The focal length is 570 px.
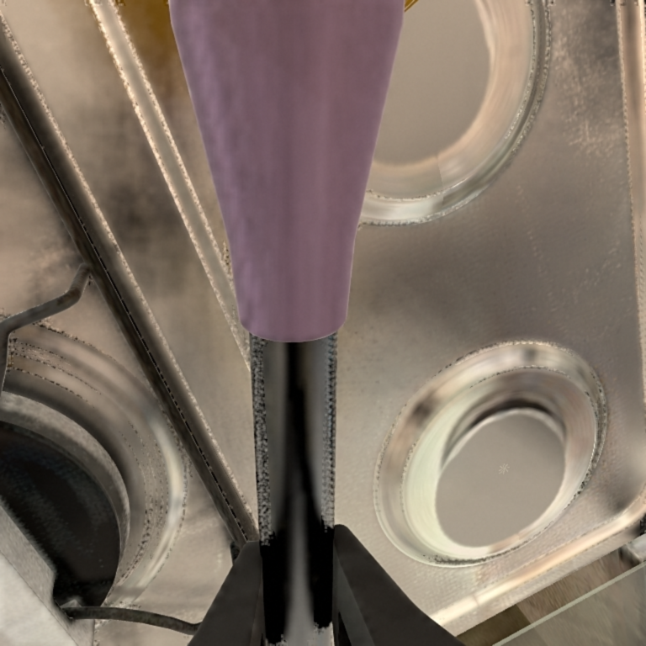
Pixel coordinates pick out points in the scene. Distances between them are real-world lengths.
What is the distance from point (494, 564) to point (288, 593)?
285 millimetres

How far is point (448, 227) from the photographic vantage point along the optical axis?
25.1cm

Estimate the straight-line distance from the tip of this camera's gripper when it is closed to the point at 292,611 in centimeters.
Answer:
1.2

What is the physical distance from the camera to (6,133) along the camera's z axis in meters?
0.189

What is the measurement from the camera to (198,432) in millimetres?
249

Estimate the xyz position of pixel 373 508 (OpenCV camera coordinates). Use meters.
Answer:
(0.027, 0.097, 0.296)

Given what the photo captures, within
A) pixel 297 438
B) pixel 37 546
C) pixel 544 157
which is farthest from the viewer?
pixel 544 157

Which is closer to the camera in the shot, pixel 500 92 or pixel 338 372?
pixel 500 92

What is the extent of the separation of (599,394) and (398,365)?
0.127 m

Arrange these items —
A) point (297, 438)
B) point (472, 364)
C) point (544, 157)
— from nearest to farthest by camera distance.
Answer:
1. point (297, 438)
2. point (544, 157)
3. point (472, 364)

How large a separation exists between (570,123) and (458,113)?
61 mm

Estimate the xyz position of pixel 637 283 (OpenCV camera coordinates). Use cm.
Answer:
(16.3, -2.1, 29.5)

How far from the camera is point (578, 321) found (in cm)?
29.2

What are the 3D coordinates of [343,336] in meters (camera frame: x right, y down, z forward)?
(0.009, 0.006, 0.255)

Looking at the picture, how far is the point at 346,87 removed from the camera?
6.2cm

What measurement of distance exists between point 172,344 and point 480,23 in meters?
0.172

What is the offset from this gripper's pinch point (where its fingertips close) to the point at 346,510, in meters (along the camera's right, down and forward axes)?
(0.017, 0.051, 0.183)

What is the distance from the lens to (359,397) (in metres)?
0.269

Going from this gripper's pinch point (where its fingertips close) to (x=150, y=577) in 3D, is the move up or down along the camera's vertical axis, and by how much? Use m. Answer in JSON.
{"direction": "down", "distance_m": 0.076}

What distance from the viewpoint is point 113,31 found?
7.31 inches

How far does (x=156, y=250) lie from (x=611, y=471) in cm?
29.4

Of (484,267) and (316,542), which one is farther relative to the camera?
(484,267)

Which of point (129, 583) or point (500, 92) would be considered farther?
point (129, 583)

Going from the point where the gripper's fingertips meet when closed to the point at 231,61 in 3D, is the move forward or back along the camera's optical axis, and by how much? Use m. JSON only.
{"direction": "back", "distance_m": 0.049}

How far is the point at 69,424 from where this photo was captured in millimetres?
214

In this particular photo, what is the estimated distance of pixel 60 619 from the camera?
20.7 cm

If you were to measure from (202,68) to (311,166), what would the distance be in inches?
0.62
